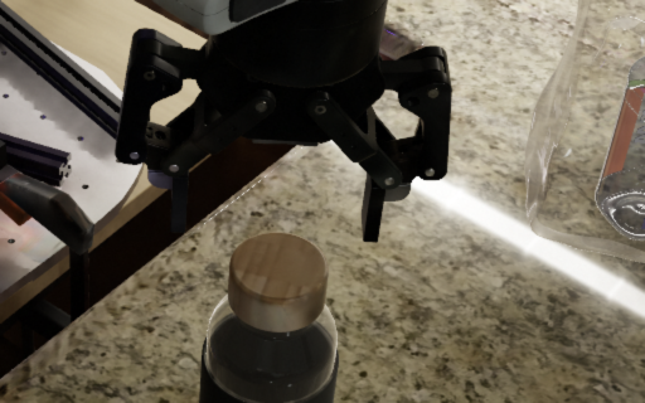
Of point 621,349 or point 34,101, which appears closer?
point 621,349

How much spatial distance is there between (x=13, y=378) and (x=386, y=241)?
286 millimetres

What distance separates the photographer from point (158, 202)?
5.639 feet

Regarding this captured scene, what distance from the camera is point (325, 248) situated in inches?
44.12

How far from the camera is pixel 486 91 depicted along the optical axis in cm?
127.1

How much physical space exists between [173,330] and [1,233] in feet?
0.622

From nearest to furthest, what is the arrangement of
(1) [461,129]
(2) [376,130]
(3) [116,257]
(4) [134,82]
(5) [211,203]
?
(4) [134,82] → (2) [376,130] → (1) [461,129] → (5) [211,203] → (3) [116,257]

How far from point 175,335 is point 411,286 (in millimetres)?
171

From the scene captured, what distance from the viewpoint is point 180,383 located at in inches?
40.04

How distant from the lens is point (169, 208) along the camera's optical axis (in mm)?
1711

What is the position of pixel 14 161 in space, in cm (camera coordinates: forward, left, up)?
(119.7, 23.4, 3.0)

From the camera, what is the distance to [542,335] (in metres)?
1.077

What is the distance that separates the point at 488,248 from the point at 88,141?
1.098 ft

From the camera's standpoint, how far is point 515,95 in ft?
4.169

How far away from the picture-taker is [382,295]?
1092 millimetres

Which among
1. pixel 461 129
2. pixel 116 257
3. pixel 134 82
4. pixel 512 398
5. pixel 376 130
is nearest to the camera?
pixel 134 82

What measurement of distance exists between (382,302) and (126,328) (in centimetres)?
17.6

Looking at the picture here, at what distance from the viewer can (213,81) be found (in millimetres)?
684

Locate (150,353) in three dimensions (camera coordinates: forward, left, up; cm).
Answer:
(103.4, 11.3, -10.0)

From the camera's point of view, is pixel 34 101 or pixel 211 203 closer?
pixel 34 101

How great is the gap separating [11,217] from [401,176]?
49.9 centimetres

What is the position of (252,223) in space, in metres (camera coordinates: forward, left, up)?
(1.133, 0.050, -0.016)
